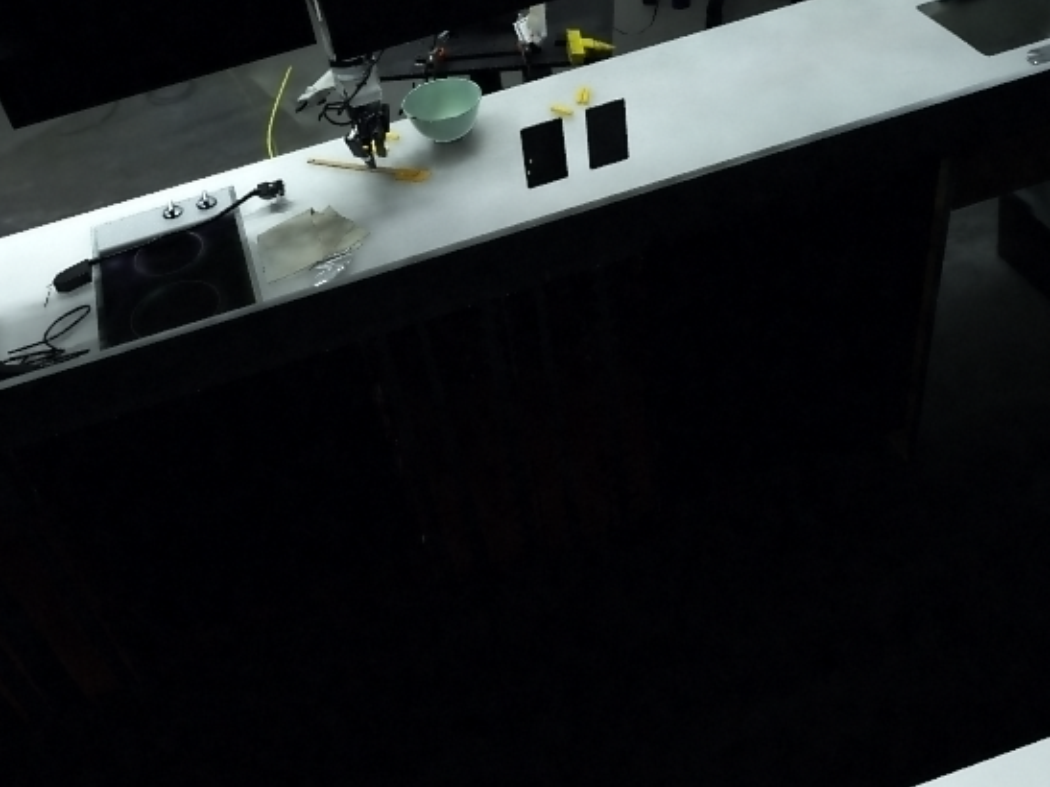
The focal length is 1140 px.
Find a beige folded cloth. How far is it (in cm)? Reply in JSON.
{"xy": [294, 237], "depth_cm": 220.1}
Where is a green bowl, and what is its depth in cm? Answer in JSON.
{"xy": [438, 100], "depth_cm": 243.2}
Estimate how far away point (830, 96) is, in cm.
227.3
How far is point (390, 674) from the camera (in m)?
2.476
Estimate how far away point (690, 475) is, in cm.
250.7
